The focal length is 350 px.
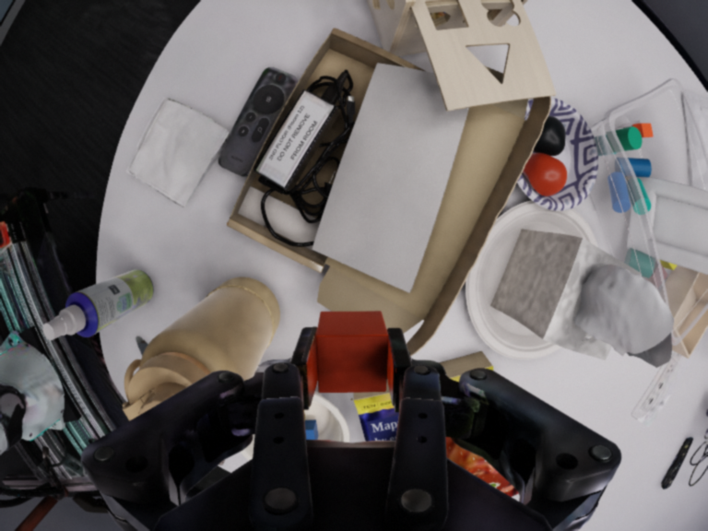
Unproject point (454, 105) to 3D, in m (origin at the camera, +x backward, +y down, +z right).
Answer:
(-0.278, -0.141, 0.088)

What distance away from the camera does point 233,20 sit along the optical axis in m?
0.366

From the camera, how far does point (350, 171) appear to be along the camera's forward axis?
1.204ft

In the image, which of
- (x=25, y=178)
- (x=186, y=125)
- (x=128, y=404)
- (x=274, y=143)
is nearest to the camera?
(x=128, y=404)

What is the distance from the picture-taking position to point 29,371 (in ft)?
1.147

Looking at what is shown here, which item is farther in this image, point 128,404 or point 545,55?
point 545,55

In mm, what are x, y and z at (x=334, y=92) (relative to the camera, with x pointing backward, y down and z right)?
(-352, -190, -22)

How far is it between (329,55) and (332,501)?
0.447 m

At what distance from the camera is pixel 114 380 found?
1.474ft

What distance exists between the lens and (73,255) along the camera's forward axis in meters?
1.161

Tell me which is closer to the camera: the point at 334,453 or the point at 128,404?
the point at 334,453

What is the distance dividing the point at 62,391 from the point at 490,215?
0.654 meters

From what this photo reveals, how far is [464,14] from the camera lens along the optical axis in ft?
0.857

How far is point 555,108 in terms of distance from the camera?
376 millimetres

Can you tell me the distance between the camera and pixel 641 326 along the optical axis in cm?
23.2

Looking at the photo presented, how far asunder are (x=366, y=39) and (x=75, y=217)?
1411 millimetres

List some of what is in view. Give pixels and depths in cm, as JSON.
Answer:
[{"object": "white flat box", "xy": [401, 203], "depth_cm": 35.2}, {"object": "red cube", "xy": [341, 344], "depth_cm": 14.1}, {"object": "wooden shape sorter cube", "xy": [459, 72], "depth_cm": 27.2}, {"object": "grey tissue box", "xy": [569, 261], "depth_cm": 31.4}]

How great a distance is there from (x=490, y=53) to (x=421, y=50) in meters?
0.103
